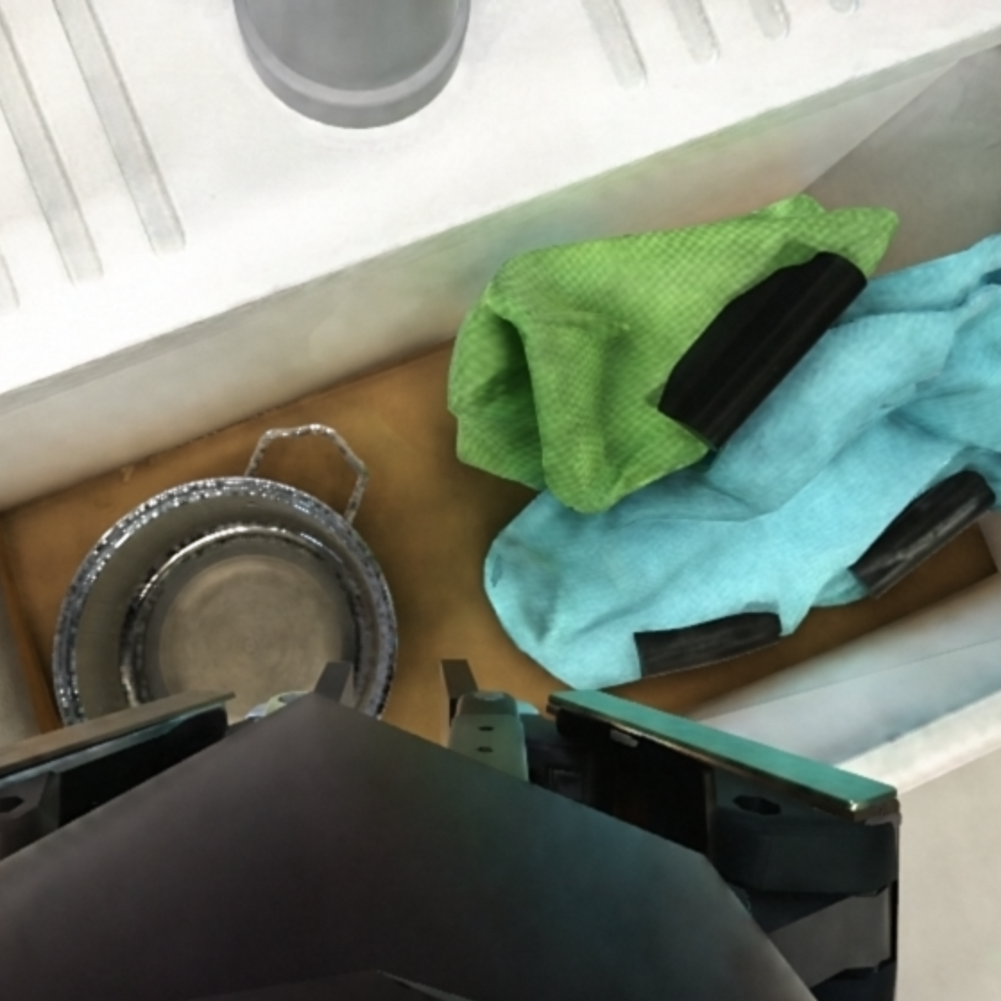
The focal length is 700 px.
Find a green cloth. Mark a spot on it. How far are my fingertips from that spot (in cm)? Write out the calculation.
Where the fingertips would meet: at (397, 705), depth ≈ 18.3 cm
Green cloth: at (686, 366), depth ≈ 16.8 cm
Ahead = object depth − fingertip depth = 16.8 − 18.3 = -1.5 cm
Right of the fingertips ≈ 7.0 cm
Down from the fingertips ≈ -8.6 cm
Straight-line distance = √(ahead² + right² + down²) = √((-1.5)² + 7.0² + (-8.6)²) = 11.2 cm
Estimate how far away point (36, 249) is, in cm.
14.7
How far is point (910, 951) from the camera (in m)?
0.734
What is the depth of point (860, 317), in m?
0.163
